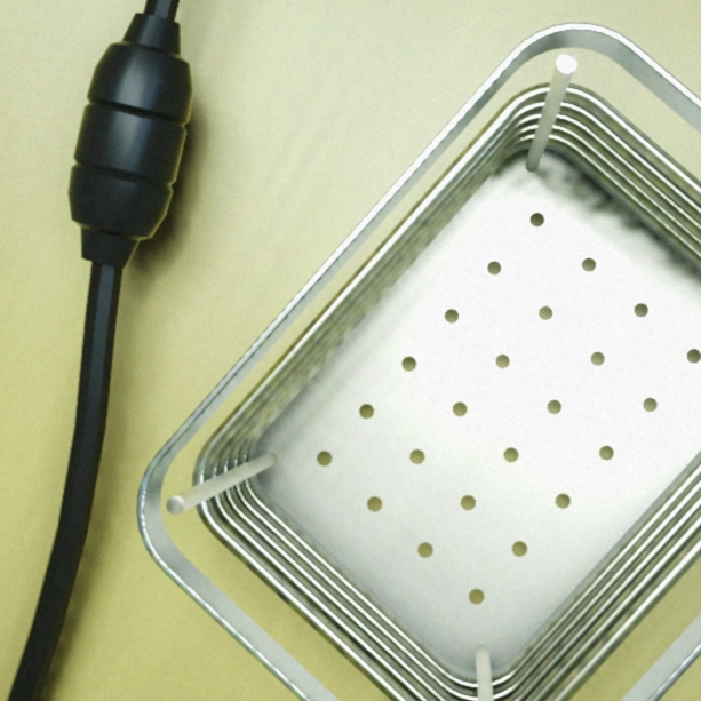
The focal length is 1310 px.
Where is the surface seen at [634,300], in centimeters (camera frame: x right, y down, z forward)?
(5.8, -1.0, 26.8)

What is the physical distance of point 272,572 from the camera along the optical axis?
0.215 meters

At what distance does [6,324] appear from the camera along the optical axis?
0.288 meters

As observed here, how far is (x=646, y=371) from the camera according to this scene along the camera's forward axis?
0.267 meters

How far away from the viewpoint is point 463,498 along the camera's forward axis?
0.917ft

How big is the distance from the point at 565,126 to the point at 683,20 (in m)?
0.060

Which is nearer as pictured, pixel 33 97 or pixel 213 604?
pixel 213 604

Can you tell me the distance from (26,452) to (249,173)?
0.257 ft

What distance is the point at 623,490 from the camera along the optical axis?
0.878 feet

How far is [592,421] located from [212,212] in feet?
0.304

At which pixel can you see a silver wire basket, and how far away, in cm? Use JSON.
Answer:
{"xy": [275, 490], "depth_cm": 27.4}

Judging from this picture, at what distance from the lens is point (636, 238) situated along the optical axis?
268 millimetres

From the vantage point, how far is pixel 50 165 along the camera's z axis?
0.944ft

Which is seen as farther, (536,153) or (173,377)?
(173,377)

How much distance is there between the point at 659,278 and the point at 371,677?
105 mm

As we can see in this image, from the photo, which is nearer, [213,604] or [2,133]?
[213,604]

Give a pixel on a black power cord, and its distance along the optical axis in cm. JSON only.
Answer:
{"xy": [141, 112], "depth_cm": 24.8}

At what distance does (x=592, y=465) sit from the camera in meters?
0.268

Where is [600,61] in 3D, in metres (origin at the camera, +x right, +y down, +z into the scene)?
(0.053, -0.061, 0.278)
